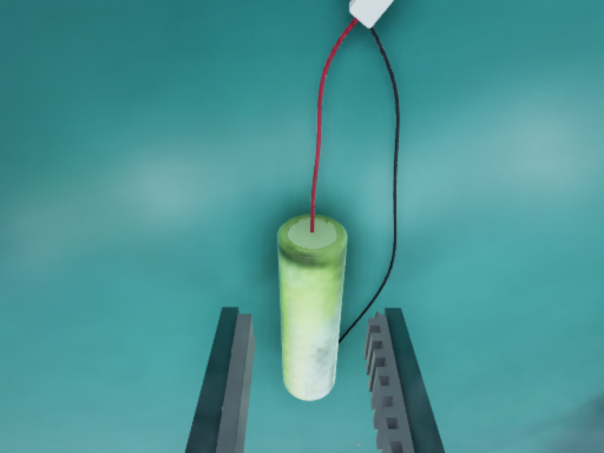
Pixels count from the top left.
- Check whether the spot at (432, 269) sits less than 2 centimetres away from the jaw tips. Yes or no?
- no
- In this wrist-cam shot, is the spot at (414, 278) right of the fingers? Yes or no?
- yes
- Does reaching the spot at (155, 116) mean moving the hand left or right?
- left
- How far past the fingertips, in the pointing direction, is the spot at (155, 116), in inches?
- approximately 0.6 inches
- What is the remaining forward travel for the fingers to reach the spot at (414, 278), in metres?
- approximately 0.014 metres
